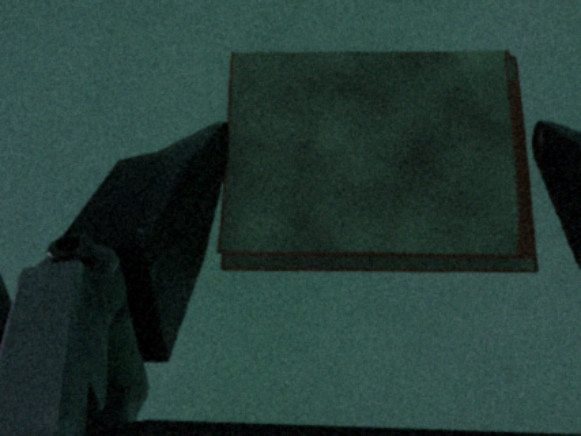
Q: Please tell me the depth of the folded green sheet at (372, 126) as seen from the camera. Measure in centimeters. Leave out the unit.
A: 13
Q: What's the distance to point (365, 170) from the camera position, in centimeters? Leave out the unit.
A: 13
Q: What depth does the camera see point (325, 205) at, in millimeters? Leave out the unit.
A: 125
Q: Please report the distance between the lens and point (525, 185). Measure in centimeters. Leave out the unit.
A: 13
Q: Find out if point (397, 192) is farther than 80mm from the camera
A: yep
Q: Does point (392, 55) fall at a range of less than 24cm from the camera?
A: yep
